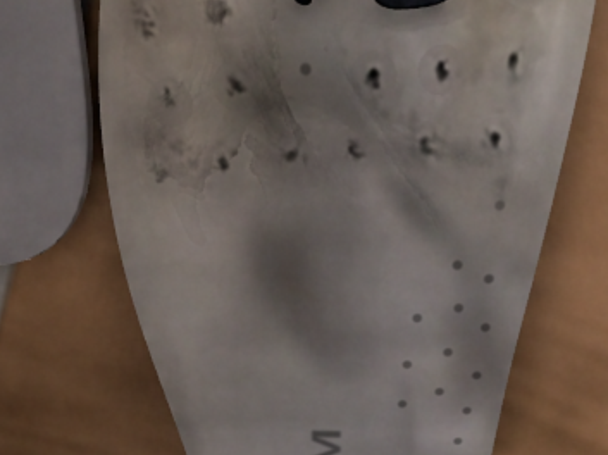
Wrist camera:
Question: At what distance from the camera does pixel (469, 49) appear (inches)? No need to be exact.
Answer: 4 inches

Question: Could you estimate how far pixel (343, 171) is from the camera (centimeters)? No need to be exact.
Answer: 10 centimeters

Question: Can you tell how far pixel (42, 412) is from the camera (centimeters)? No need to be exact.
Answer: 13 centimeters

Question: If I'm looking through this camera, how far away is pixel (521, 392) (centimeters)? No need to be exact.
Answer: 11 centimeters

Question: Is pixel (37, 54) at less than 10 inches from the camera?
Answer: yes

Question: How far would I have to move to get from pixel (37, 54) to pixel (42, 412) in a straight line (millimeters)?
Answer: 82 millimeters

